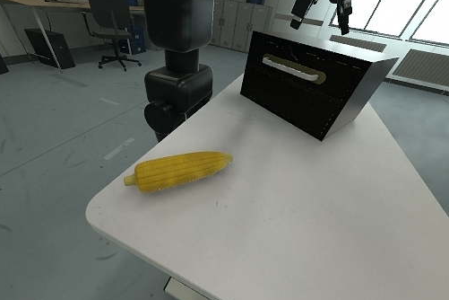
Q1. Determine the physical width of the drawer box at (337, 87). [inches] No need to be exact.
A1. The drawer box at (337, 87): about 15 inches.

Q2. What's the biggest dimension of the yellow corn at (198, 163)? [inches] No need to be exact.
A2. Estimated 7 inches.

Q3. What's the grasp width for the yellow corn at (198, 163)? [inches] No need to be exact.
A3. About 2 inches, judging by the image.

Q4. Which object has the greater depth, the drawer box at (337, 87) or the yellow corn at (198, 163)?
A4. I'd go with the drawer box.

